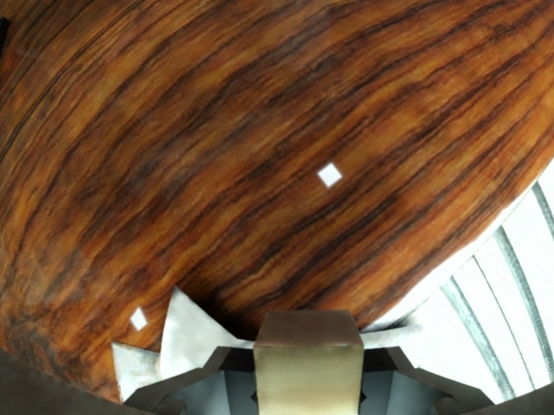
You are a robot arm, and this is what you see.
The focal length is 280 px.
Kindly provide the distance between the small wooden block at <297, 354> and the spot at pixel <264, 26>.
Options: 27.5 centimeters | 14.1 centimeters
14.1 centimeters
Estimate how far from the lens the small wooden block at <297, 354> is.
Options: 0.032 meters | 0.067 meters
0.067 meters
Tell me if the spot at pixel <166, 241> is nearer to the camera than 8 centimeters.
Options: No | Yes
No
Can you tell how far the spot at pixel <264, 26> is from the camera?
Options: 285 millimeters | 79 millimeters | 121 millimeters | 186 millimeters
121 millimeters
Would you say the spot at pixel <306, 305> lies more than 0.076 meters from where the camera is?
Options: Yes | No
Yes
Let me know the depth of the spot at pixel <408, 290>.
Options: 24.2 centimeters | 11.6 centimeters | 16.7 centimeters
11.6 centimeters
